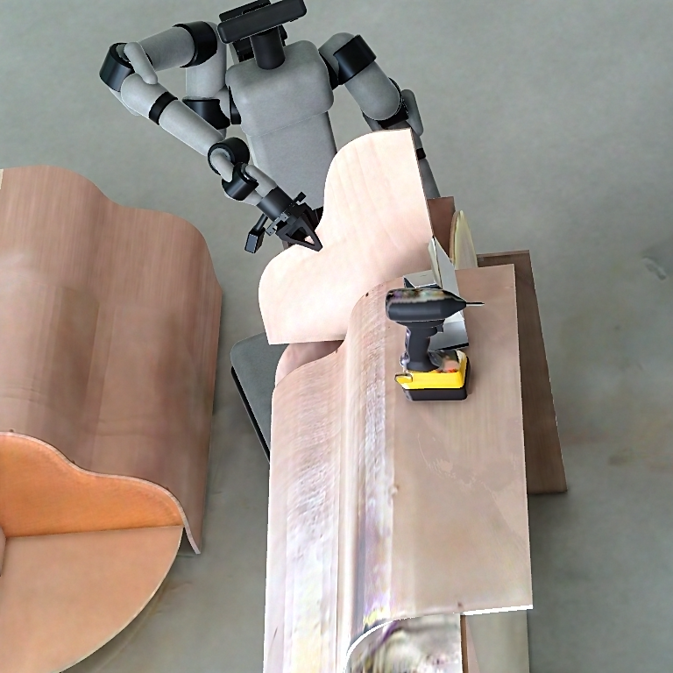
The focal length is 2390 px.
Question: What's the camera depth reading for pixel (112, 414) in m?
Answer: 5.44

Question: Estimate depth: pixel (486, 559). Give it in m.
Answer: 3.90

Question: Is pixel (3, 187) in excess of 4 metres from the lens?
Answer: Yes.

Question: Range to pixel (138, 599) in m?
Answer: 5.35

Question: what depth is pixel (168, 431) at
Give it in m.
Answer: 5.46

